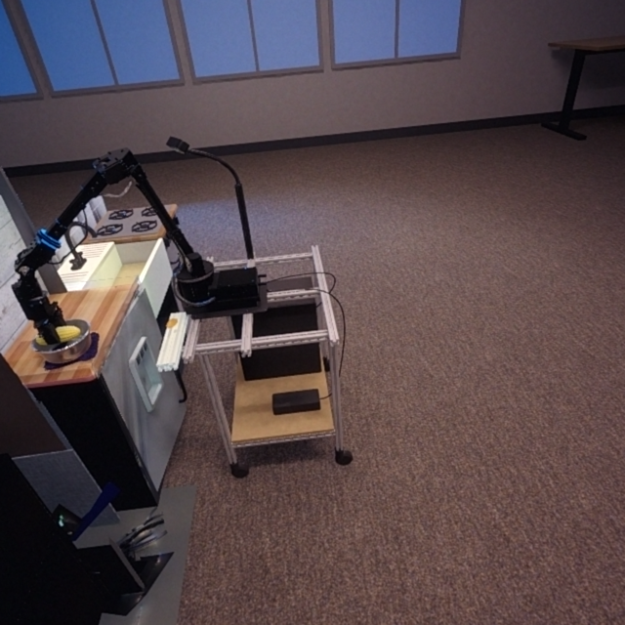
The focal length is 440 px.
Give the depth of pixel (557, 371) relative to the camera.
1.55 m or so.
Guess how far the grey panel at (124, 377) is from the lens.
Estimated at 1.08 m.
As seen in the photo, which lies farther from the camera: pixel (249, 328) or pixel (280, 457)?
Pixel (280, 457) is farther.
Order the purple towel at (87, 354) and pixel (555, 284) by distance to the camera: which is closest?
I'd say the purple towel at (87, 354).
Say how much deeper pixel (142, 265) sits than pixel (604, 447).
0.25 m behind.
